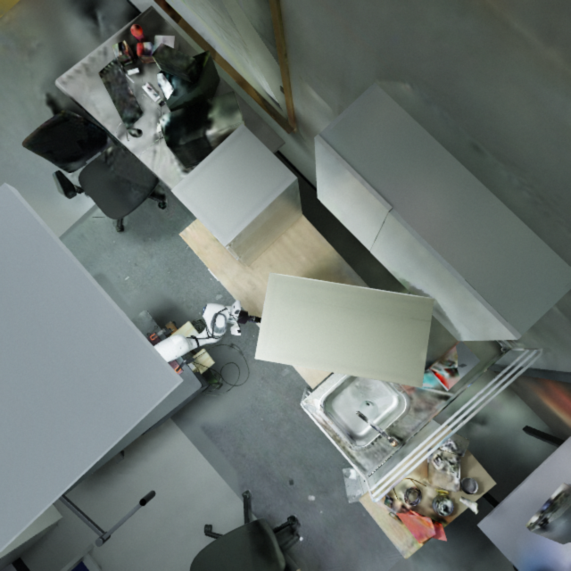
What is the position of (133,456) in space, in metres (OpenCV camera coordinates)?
(-1.153, 1.295, 3.793)

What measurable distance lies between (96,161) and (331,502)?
118.07 inches

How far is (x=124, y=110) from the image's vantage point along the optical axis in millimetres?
3328

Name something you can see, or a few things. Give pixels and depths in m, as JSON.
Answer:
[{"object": "light grey cabinet", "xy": [237, 179], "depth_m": 2.351}, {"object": "beige cabinet", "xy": [385, 348], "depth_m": 2.121}, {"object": "chair", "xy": [226, 554], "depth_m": 3.205}]

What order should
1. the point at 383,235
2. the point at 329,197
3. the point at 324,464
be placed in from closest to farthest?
the point at 383,235 < the point at 329,197 < the point at 324,464

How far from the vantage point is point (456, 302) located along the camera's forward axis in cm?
191.7

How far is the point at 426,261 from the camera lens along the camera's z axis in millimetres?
1838

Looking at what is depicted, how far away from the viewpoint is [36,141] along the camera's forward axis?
3178 millimetres

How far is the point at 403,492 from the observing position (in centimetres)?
277.7

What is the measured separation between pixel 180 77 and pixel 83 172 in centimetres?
113.4

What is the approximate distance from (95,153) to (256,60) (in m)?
1.616

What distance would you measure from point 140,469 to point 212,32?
3063 mm

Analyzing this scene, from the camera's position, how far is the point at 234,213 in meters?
2.332

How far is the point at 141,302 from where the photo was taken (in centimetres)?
393.0

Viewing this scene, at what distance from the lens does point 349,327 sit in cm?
214.2

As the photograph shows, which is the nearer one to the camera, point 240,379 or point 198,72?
point 198,72

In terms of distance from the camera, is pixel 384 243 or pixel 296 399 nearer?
pixel 384 243

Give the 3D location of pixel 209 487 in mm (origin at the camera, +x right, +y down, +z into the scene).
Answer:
(-568, 1504, 3725)
